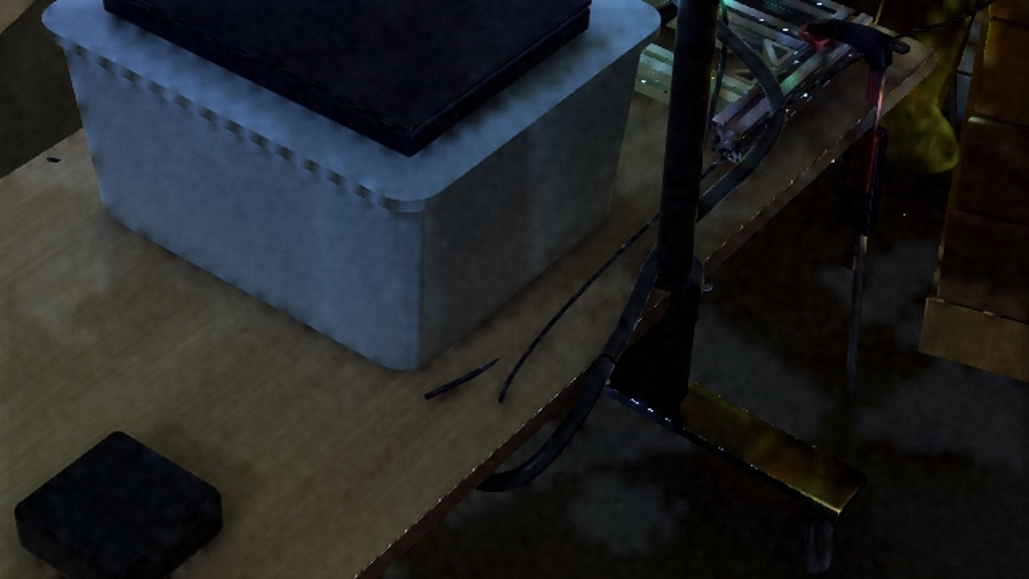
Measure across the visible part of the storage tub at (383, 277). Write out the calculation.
True span ~ 48.5 cm
Edge pixels: (98, 184), (613, 184)
Apparent span = 613 - 98 = 515 px
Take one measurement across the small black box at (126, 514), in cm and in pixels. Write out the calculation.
True span ~ 12.9 cm
Edge pixels: (54, 569), (186, 470)
Apparent span = sqrt((186 - 54)**2 + (569 - 470)**2) = 165 px
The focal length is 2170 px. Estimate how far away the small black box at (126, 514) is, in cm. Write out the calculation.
Distance from the camera = focal length * true span / apparent span = 2170 * 12.9 / 165 = 169.7 cm
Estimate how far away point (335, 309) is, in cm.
192.2
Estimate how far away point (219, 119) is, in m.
1.847
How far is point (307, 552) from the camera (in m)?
1.752
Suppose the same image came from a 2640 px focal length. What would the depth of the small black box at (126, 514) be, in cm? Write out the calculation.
Distance from the camera = focal length * true span / apparent span = 2640 * 12.9 / 165 = 206.4 cm
